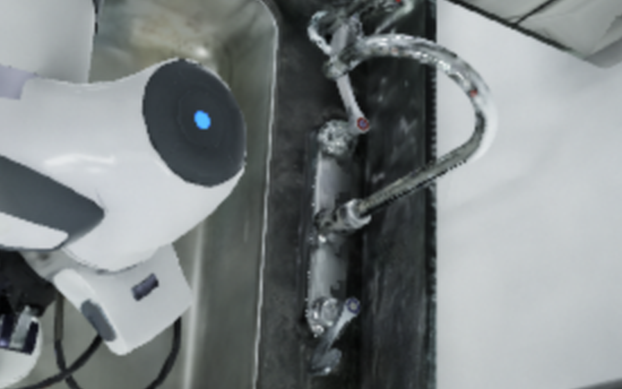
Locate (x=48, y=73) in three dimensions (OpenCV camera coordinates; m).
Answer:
(-0.137, -0.063, 0.561)

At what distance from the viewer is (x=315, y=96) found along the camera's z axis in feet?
4.027

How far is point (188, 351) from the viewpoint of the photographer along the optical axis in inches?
46.58

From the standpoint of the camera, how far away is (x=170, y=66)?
0.565 metres

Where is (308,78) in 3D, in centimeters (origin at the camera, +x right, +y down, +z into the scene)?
(-0.4, -12.9, 123.1)

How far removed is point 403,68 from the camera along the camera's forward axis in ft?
4.013

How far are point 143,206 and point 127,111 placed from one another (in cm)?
5.4

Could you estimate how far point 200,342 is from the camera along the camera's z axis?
1.181 meters

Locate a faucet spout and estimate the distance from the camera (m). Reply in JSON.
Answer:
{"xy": [458, 159], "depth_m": 0.993}

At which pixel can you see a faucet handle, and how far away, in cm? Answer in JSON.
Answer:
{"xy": [317, 367], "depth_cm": 99.2}

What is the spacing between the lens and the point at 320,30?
4.096 ft

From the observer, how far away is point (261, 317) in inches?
43.26

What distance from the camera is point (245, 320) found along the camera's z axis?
1119 millimetres
